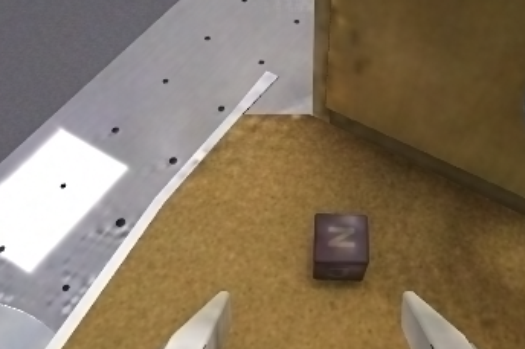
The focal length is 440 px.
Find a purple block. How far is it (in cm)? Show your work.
Position in the image: (347, 246)
Edge pixels: (341, 213), (341, 280)
Size in the image = 280 - 213 = 67 px
True size ≈ 4.1 cm
Depth = focal length · true size / size in the image = 440 · 4.1 / 67 = 26.9 cm
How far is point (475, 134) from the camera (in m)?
0.266
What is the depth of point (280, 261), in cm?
28.0
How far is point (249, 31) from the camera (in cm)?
66.4
